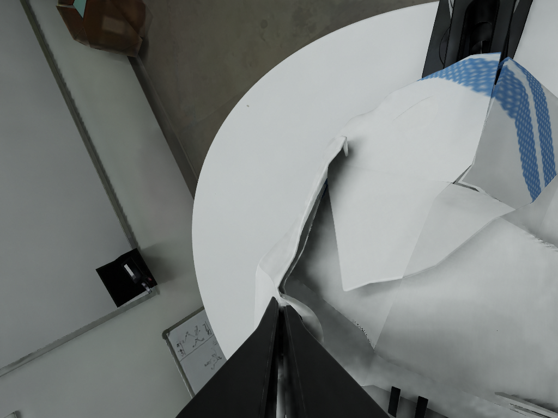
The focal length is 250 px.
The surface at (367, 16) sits 0.919 meters from the camera.
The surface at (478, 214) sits 0.086 meters from the camera.
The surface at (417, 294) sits 0.093 meters from the camera.
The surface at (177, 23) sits 1.484 meters from the camera.
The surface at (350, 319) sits 0.108 meters from the camera.
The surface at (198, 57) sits 1.453 meters from the camera.
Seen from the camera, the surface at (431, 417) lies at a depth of 0.132 meters.
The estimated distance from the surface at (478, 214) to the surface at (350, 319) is 0.063 meters.
